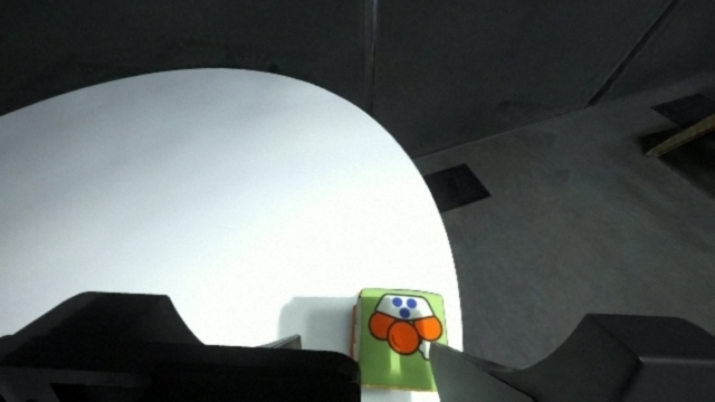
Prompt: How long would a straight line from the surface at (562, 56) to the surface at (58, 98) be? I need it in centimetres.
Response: approx 180.2 cm

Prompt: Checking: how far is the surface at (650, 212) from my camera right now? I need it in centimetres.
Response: About 122.0 cm.

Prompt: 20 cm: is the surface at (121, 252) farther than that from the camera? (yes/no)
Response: yes

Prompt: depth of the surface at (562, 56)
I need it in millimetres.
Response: Around 1200 mm.

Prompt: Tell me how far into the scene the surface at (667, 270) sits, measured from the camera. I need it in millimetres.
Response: 1063 mm from the camera.

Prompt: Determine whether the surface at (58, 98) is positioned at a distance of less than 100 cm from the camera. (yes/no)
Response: yes

